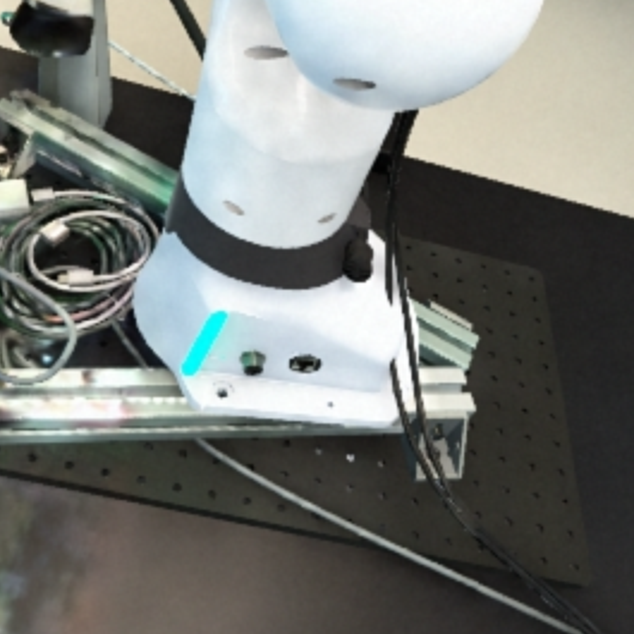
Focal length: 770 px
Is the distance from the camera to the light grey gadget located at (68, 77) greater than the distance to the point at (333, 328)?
Yes.
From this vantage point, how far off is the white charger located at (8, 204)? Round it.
I'd estimate 61 centimeters.
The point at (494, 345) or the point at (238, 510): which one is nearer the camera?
Should be the point at (238, 510).
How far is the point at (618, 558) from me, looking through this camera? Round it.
Roughly 64 centimeters.
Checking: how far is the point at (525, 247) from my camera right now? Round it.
It's about 81 centimeters away.
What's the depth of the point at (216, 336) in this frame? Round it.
Roughly 50 centimeters.
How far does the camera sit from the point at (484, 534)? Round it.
Around 54 centimeters.
